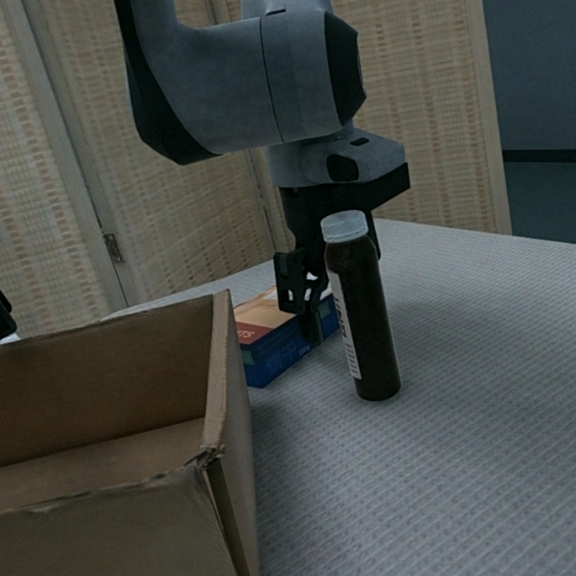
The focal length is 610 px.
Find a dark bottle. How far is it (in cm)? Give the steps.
Position in the image: (346, 263)
Opposite edges: (339, 324), (388, 314)
Apparent size = sqrt((388 - 339)^2 + (324 - 314)^2) = 50 px
True size: about 4.1 cm
Depth = focal length * true size / apparent size = 610 * 4.1 / 50 = 50.0 cm
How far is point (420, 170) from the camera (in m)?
1.194
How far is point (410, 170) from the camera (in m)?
1.200
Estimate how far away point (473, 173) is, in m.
1.165
